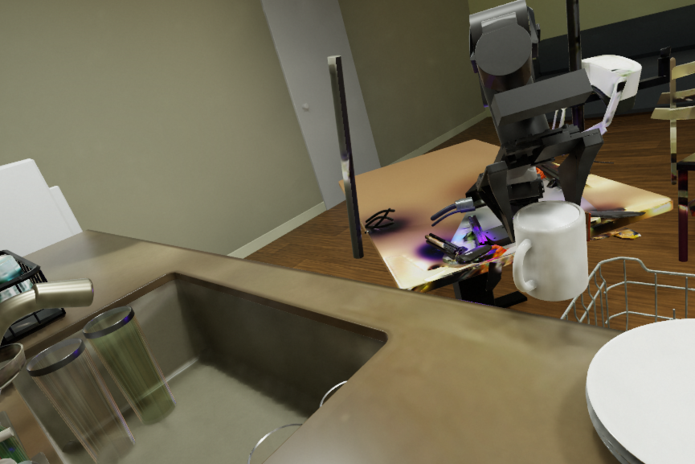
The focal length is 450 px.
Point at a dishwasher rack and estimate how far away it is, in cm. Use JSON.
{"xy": [686, 280], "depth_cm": 84.4}
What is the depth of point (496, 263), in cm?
97.6
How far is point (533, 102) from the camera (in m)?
0.443
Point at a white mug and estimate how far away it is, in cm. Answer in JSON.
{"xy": [564, 263], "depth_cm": 51.0}
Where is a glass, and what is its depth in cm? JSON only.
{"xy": [116, 342], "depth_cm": 87.8}
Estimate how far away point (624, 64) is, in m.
1.184
